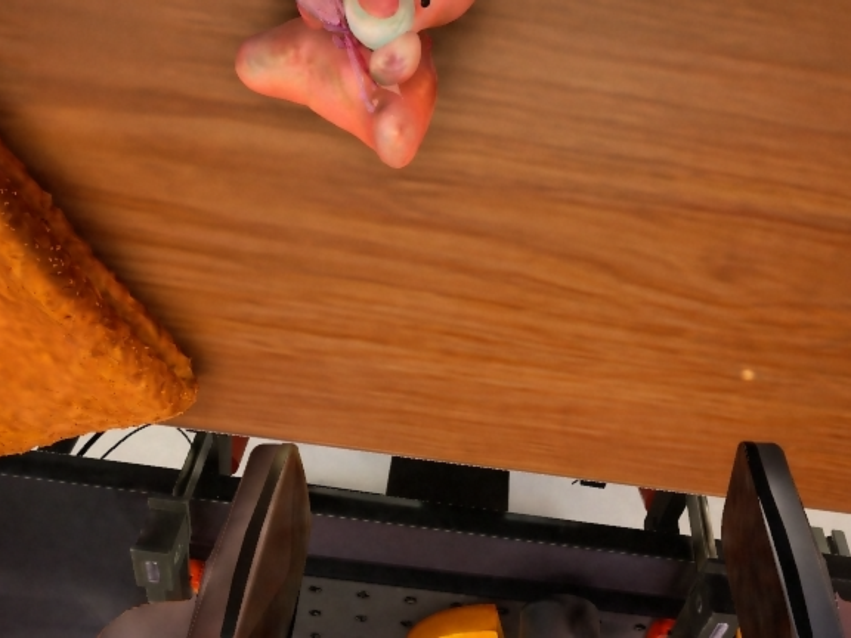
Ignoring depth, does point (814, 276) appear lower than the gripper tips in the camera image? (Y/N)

N.

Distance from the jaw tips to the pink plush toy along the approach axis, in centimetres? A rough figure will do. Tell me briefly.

Still 9 cm.

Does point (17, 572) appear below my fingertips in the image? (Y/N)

Y.

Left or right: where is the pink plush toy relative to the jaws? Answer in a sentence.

Pretty sure it's left.

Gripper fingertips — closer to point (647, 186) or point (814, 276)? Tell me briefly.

point (647, 186)

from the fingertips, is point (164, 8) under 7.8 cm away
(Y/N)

N.

